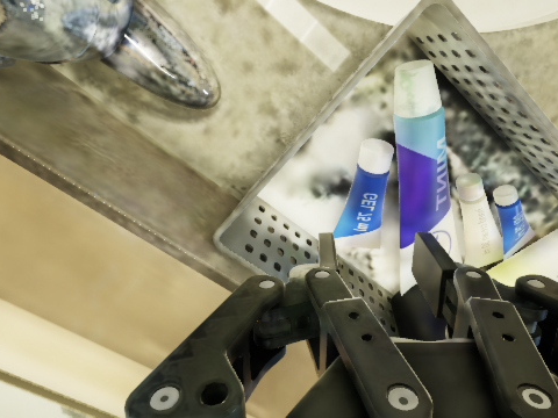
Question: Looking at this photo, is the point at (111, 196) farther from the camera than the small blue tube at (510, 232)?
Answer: no

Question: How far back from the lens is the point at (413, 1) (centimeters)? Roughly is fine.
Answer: 26 cm

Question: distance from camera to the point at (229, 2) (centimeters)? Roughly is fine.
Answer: 19 cm

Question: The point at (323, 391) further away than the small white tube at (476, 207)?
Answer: no

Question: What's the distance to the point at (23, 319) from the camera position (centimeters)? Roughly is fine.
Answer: 12 cm

